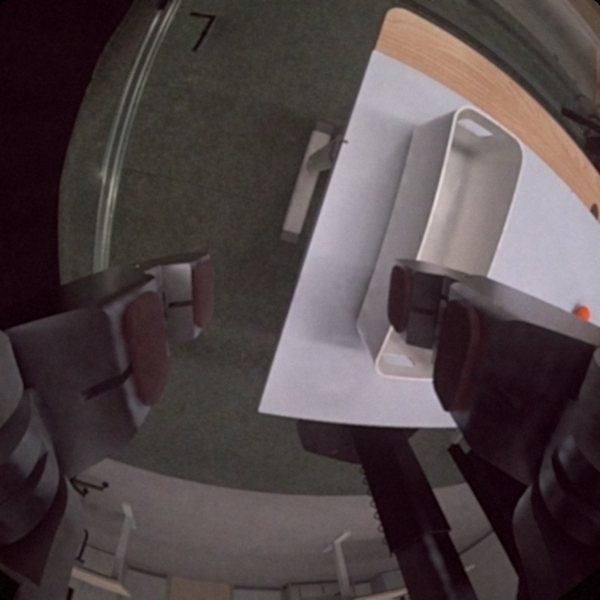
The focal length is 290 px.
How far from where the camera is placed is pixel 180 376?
1169 millimetres

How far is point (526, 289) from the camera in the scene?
38.2 cm

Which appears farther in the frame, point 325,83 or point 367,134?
point 325,83

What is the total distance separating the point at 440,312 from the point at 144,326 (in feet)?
0.32

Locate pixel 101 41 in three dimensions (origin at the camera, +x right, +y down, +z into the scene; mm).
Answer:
(-696, -903, 546)

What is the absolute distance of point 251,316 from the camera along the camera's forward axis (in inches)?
43.07

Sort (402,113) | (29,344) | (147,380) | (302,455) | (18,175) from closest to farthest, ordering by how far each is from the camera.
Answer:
(29,344) < (147,380) < (402,113) < (18,175) < (302,455)

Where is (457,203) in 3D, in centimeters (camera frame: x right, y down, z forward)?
(19.2, -11.8, 30.5)

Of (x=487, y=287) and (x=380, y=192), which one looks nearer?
(x=487, y=287)

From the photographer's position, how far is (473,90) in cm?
27.4

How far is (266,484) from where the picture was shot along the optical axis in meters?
1.55

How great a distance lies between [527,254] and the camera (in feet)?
1.17

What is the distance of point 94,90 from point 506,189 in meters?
1.26

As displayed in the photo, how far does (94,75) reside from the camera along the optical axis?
25.59 inches

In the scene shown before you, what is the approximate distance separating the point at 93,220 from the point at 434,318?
117.2 centimetres

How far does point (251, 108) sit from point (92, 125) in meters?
0.61

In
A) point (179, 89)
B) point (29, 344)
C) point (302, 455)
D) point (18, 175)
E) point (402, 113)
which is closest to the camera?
point (29, 344)

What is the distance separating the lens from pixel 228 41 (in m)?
0.69

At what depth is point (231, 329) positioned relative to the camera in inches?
43.56

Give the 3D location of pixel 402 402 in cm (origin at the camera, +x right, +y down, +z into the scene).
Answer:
(16.8, 16.8, 43.5)

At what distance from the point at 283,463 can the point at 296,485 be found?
27.7 centimetres

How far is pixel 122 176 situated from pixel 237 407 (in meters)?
1.09

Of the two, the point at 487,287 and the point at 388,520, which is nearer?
the point at 487,287
